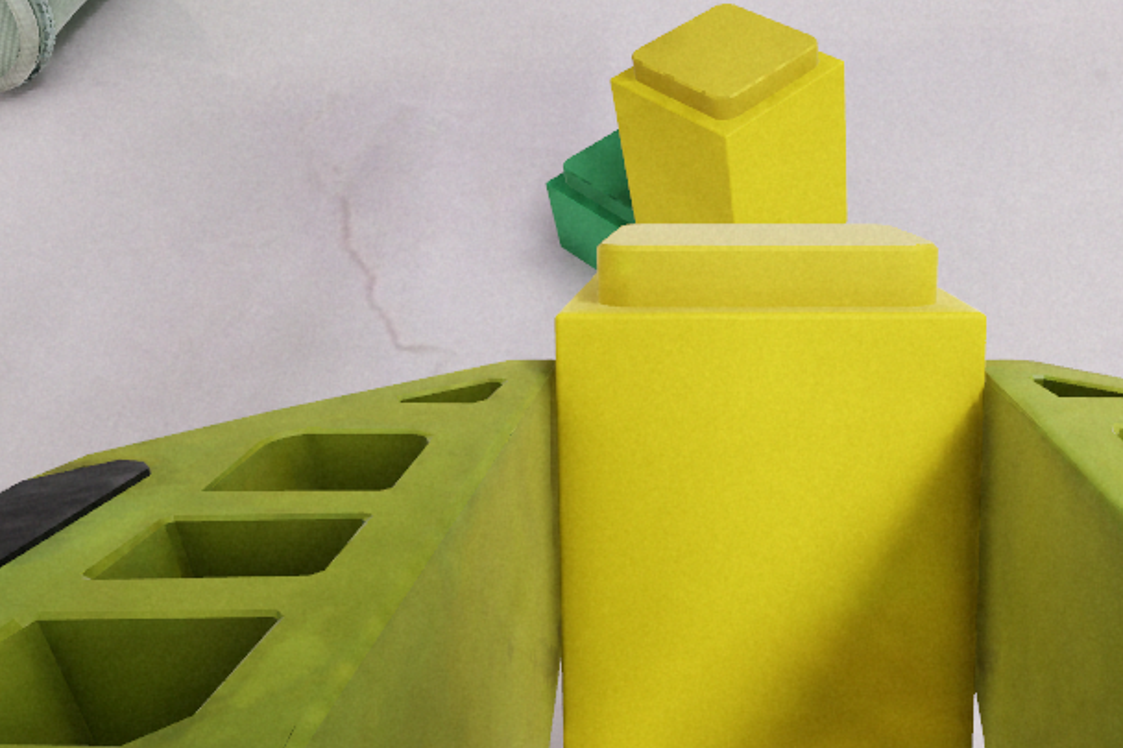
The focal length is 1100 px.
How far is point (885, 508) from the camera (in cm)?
8.3
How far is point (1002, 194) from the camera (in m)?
0.266
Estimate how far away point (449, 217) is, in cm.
28.1
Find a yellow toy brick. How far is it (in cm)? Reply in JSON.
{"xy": [741, 518], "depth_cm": 8.3}
